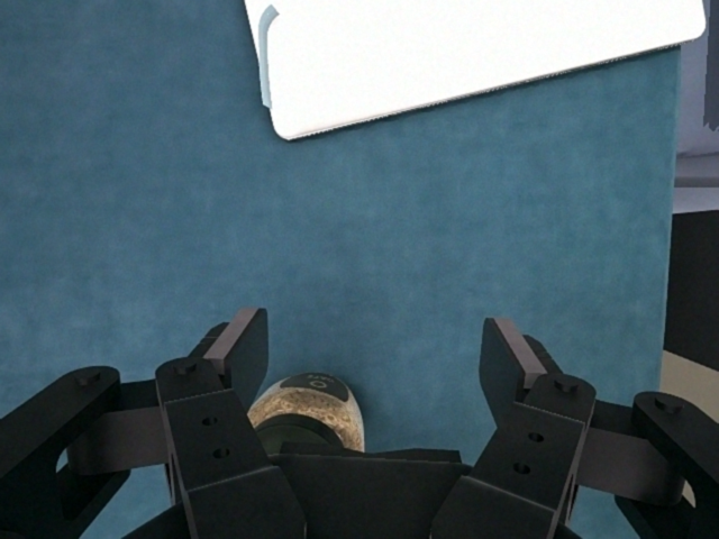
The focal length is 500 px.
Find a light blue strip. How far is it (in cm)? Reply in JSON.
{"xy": [262, 25], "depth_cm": 34.3}
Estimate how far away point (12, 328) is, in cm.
39.1
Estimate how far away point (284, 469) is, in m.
0.080
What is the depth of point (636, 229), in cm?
35.9
